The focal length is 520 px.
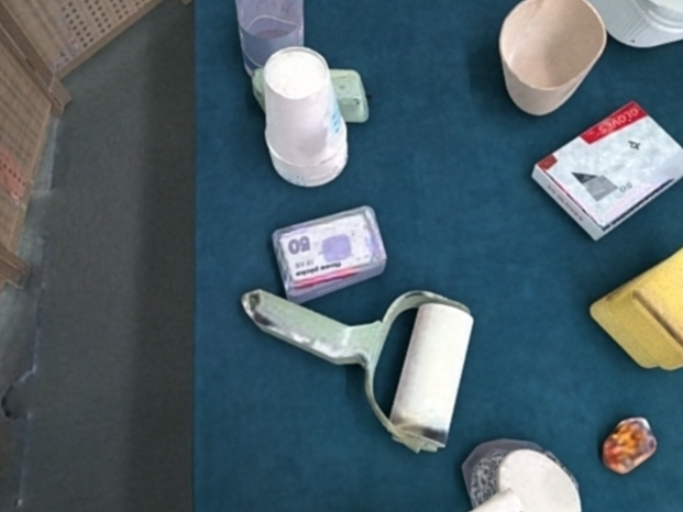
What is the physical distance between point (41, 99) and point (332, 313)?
48.83 inches

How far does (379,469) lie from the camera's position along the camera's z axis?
39.5 centimetres

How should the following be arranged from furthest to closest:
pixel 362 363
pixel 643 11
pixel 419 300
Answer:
pixel 643 11 > pixel 419 300 > pixel 362 363

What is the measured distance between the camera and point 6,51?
1.19 m

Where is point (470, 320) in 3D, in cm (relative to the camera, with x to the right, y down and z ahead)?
(10.1, 5.1, 40.6)

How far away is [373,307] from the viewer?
44.5 centimetres

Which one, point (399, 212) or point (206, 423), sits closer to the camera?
point (206, 423)

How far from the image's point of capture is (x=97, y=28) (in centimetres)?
137.8

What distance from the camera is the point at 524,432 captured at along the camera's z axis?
407 millimetres

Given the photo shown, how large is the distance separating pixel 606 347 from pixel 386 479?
21.6 centimetres

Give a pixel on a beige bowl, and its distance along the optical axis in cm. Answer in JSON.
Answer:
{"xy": [538, 67], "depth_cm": 53.2}

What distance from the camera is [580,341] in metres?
0.44

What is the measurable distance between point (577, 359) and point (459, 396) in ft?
0.35

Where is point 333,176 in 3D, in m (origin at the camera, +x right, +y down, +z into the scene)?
(-0.007, -0.075, 0.490)

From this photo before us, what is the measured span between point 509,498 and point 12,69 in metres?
1.36

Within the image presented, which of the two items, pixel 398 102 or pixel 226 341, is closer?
pixel 226 341

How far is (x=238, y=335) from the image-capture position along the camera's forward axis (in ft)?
1.42

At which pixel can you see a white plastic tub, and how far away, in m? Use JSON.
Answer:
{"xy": [627, 31], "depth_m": 0.540}

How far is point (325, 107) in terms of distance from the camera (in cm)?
41.0
